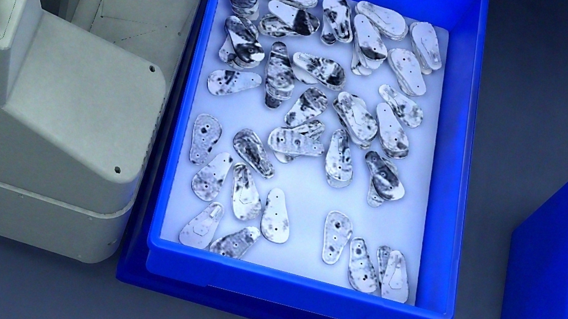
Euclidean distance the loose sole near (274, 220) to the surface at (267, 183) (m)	0.07
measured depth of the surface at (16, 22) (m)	1.43
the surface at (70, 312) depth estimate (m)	1.95
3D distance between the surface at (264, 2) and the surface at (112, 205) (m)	0.54
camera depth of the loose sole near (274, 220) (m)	1.89
